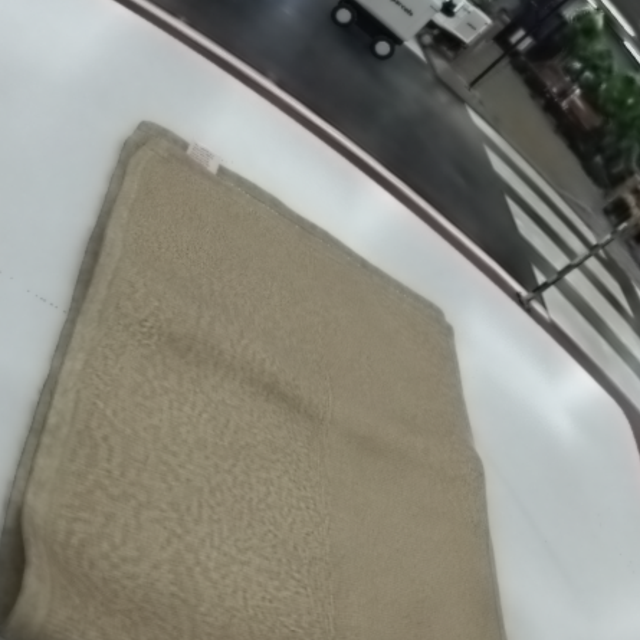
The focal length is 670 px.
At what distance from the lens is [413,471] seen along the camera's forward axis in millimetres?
435

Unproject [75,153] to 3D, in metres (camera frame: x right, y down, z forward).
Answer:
(-0.157, -0.114, 0.416)

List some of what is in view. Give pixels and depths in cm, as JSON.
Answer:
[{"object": "beige towel", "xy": [330, 433], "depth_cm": 39.9}]

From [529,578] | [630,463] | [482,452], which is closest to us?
[529,578]

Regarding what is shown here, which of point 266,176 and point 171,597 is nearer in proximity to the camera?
point 171,597

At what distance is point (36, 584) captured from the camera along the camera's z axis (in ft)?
0.679

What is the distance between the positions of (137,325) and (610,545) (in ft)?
1.833

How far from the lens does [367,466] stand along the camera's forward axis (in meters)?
0.412

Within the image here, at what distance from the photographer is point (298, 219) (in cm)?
55.1

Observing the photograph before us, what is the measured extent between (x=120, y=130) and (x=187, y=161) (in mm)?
55

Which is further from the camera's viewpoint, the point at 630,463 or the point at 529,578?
the point at 630,463

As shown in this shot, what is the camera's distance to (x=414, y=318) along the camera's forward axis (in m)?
0.577

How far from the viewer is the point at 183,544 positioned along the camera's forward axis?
0.284 m

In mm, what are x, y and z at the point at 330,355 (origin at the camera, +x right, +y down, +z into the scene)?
(7, 24, 445)

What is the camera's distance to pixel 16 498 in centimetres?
24.6

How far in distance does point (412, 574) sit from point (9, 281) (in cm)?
28.5

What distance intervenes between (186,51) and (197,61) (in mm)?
16

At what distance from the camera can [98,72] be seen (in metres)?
0.499
